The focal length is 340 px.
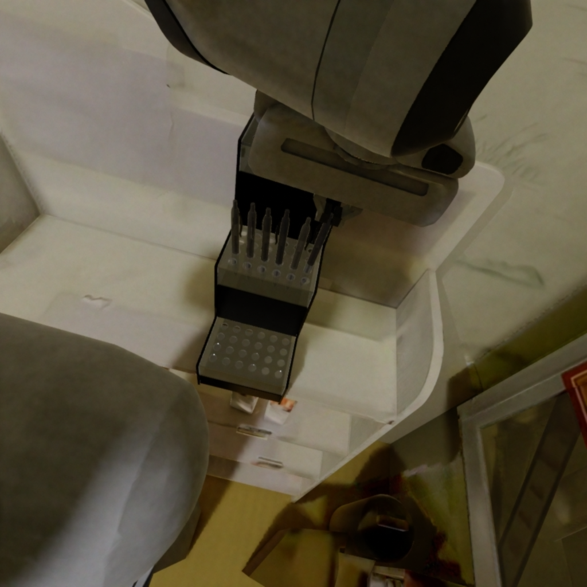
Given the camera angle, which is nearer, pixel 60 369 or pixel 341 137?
pixel 60 369

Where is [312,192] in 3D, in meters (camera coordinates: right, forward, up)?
(0.020, 0.347, 0.104)

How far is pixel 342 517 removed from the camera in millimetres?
1182

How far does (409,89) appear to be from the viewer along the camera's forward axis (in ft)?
0.452

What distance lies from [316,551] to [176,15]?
123.5 centimetres

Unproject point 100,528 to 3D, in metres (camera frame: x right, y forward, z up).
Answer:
(-0.069, 0.121, -0.084)

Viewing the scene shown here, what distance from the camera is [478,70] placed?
137 mm

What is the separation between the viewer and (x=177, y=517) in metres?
0.145

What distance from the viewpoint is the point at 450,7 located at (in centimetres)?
12.2

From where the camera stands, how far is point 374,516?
100.0 centimetres

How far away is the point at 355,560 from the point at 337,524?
0.743ft

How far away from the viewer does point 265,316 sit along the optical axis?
20.60 inches

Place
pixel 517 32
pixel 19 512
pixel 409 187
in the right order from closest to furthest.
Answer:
1. pixel 19 512
2. pixel 517 32
3. pixel 409 187

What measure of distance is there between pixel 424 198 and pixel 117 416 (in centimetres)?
30.7

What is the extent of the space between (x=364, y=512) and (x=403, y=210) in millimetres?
1020

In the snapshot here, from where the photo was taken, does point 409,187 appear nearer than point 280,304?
Yes

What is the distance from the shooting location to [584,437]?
1.539ft

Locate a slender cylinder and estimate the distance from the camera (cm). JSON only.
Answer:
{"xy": [323, 233], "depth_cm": 41.0}
